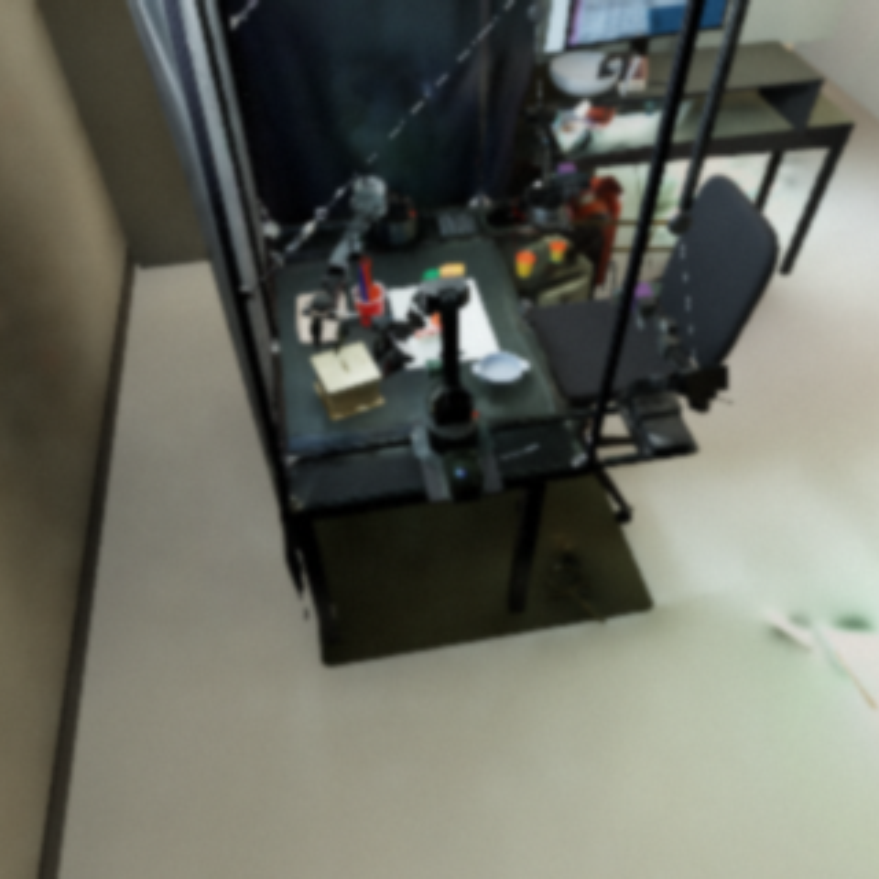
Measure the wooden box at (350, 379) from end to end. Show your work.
Physical span ≈ 16.4 cm
Opposite edges: (319, 390), (378, 370)
Apparent span = √((378 - 319)² + (390 - 370)²) = 62 px
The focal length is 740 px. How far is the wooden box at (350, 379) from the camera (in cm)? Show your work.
Distance from the camera = focal length × physical span / apparent span = 740 × 16.4 / 62 = 195.7 cm
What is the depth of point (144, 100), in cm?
311.2
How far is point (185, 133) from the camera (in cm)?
116.8
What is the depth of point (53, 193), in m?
2.73
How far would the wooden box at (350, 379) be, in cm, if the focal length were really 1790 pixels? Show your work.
Distance from the camera = focal length × physical span / apparent span = 1790 × 16.4 / 62 = 473.5 cm
